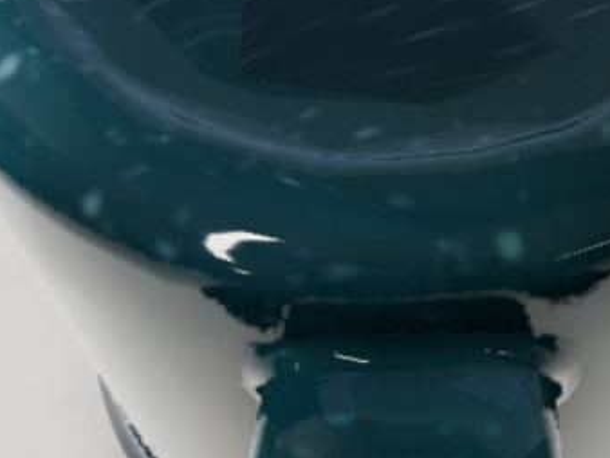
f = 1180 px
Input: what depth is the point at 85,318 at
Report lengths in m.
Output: 0.12
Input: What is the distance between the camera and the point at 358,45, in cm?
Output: 10
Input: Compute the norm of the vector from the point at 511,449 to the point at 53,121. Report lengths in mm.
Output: 45
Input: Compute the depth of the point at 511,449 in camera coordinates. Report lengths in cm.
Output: 9
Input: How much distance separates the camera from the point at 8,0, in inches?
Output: 4
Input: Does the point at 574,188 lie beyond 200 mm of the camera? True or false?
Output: False
